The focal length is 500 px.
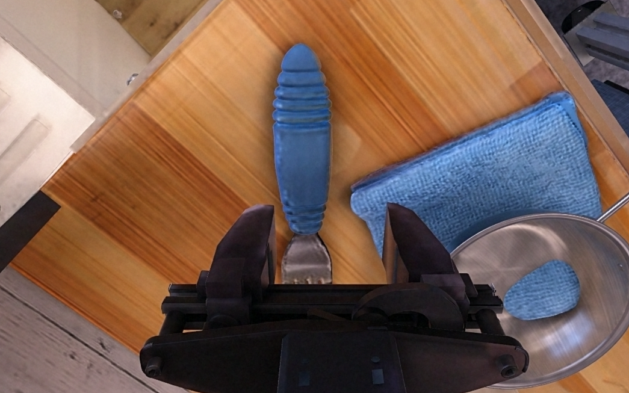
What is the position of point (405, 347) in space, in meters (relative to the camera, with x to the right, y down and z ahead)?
(0.023, 0.039, 0.129)

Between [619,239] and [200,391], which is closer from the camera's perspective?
[200,391]

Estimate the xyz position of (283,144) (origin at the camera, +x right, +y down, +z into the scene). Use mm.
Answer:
(-13, -22, 208)

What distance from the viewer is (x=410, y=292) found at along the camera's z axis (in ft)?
0.432

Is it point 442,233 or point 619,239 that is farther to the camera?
point 442,233

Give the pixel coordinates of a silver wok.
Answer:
(604, 286)

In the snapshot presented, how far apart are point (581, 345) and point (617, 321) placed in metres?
0.022

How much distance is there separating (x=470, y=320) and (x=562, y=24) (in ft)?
2.232

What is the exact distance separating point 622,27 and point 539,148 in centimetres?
46.6

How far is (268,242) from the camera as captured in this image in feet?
0.524

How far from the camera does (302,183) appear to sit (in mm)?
215

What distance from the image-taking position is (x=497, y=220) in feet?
0.693

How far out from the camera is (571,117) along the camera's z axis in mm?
214

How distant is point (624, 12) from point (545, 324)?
0.643 m

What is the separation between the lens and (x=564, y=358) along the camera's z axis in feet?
0.804

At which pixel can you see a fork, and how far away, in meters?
[292,166], 0.211 meters

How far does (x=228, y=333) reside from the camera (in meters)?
0.129

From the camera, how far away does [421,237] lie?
161 mm

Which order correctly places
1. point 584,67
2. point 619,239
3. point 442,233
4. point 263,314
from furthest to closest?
point 584,67 → point 442,233 → point 619,239 → point 263,314
